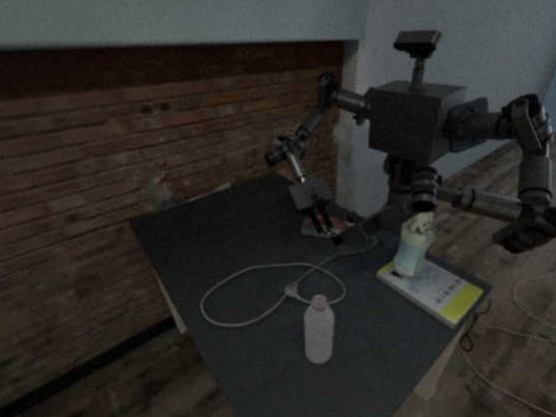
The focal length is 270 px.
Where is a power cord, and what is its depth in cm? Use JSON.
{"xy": [292, 289], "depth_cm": 85.1}
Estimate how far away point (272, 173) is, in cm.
164.6
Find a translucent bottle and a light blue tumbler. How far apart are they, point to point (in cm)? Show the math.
Translucent bottle: at (317, 351), depth ≈ 64.9 cm
Light blue tumbler: at (414, 256), depth ≈ 84.2 cm
Gap across the image ≈ 36.6 cm
Depth gap = 84.2 - 64.9 = 19.3 cm
Distance = √(gap across the image² + depth gap²) = √(36.6² + 19.3²) = 41.4 cm
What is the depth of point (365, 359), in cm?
68.9
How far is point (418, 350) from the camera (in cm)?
70.7
